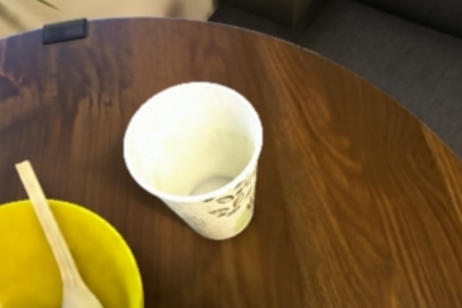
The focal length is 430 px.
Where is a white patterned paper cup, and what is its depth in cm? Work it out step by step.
Position in the image: (163, 153)
Edge pixels: (145, 103), (254, 192)
Span in pixels = √((254 − 145)² + (192 − 103)²) = 141 px
Real span ≈ 9.6 cm
Distance from the camera = focal length × real span ÷ span in pixels = 430 × 9.6 ÷ 141 = 29.3 cm
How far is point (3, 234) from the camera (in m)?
0.324
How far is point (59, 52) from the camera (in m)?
0.459
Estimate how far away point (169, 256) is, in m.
0.359
